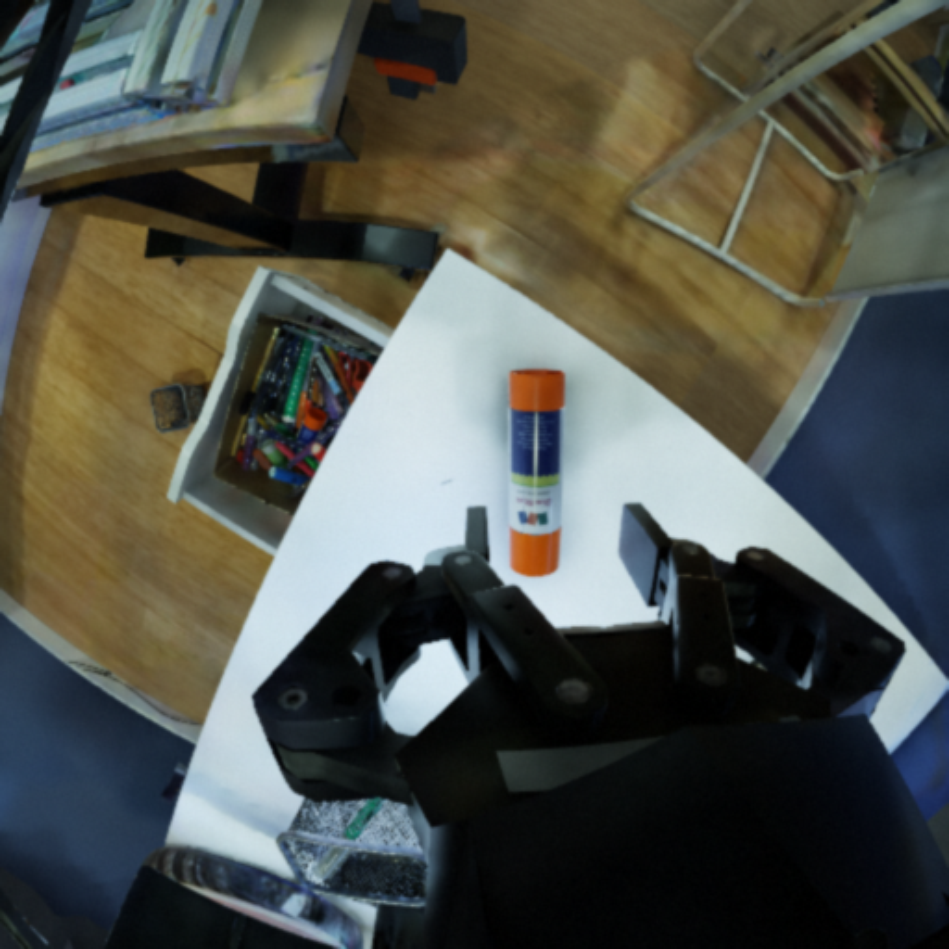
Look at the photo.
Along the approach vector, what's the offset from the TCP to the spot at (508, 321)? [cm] 8.2cm
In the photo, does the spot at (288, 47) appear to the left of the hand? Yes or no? Yes
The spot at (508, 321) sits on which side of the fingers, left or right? Left
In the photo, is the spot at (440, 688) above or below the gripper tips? Below
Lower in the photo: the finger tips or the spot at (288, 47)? The finger tips
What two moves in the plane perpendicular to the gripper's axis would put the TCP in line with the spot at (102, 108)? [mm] 199mm left; 193mm up
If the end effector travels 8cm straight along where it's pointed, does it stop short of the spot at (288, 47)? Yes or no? No
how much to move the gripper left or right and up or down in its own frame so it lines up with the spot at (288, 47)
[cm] 11.4cm left; 21.3cm up
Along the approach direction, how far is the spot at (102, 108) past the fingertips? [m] 0.010m
